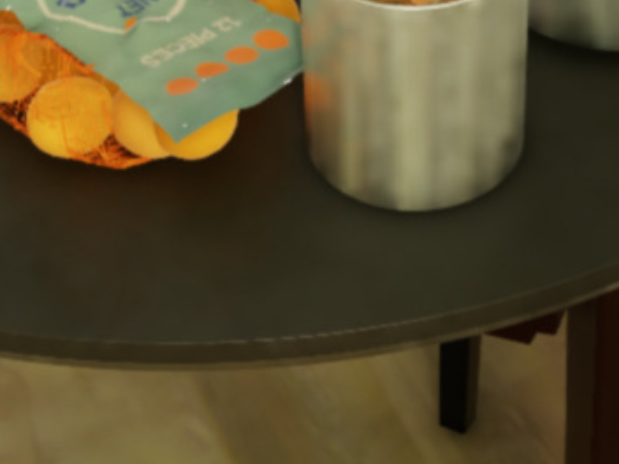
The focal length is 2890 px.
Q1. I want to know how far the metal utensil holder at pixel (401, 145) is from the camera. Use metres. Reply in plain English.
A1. As far as I can tell, the metal utensil holder at pixel (401, 145) is 1.67 meters from the camera.

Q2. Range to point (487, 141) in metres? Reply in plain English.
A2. The image puts point (487, 141) at a depth of 1.69 meters.

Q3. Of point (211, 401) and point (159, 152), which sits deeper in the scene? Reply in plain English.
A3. Of the two, point (211, 401) and point (159, 152), the farther is point (211, 401).

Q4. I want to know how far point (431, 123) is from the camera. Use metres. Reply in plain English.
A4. From where the picture was taken, point (431, 123) is about 1.66 meters away.

